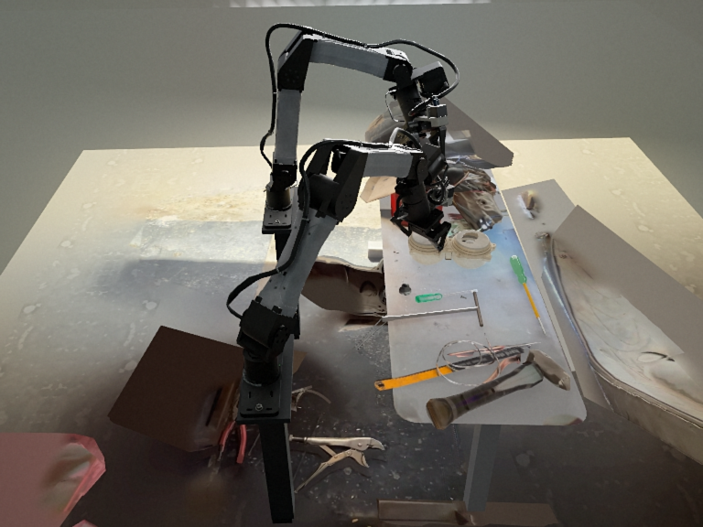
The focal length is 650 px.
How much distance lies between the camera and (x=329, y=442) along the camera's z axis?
1.65 m

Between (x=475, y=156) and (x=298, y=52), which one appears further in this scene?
(x=475, y=156)

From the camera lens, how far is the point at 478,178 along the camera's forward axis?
1.70m

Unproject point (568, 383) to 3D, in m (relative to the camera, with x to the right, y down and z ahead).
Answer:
(0.402, 0.223, 1.207)

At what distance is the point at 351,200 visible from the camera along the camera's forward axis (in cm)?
116.9

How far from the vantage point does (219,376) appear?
1815 millimetres

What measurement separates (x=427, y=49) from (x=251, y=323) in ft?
2.79

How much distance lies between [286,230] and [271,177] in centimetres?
15.4

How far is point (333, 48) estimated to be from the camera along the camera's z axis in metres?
1.48

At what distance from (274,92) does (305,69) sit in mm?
105

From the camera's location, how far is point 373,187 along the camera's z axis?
1808mm

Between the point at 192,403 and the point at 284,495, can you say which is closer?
the point at 284,495

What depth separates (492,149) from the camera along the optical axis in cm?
179.3

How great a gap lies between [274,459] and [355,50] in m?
0.92

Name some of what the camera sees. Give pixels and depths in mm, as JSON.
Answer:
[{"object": "locking pliers", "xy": [332, 446], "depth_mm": 1637}, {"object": "yellow shafted screwdriver", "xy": [515, 265], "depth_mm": 1521}, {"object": "black handled hammer", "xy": [524, 379], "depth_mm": 1207}, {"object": "dark brown slab", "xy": [199, 398], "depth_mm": 1737}]

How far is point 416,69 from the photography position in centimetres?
157.2

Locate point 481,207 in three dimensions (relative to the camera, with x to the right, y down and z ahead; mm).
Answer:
(329, -143, 1657)

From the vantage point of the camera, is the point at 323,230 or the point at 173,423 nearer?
the point at 323,230
